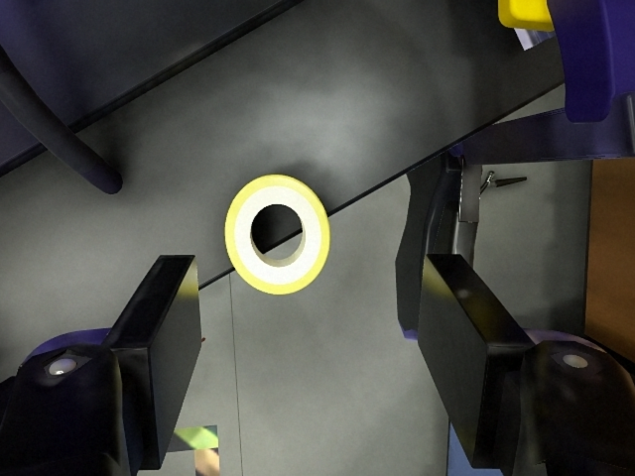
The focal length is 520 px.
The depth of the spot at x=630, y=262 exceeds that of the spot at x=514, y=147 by 65.6 cm.
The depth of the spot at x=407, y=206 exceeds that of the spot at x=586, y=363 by 96.1 cm.
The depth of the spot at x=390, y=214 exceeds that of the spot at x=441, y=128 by 83.2 cm.
